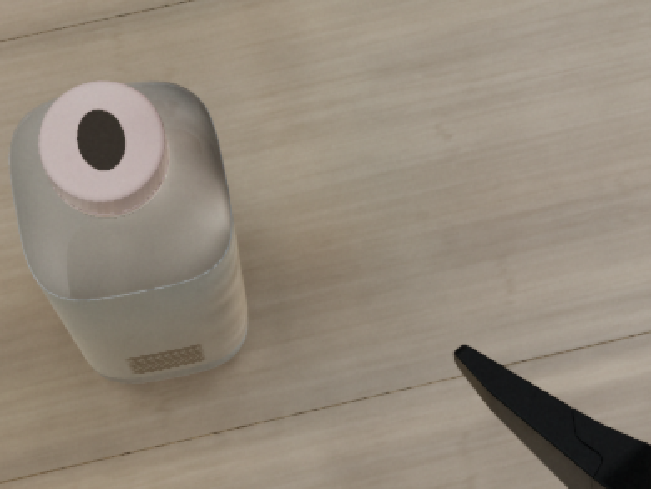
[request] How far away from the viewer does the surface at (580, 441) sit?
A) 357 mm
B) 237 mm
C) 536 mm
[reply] C)
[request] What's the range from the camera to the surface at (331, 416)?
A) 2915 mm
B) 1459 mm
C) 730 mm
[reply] C)
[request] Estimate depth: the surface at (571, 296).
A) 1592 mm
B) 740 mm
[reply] B)
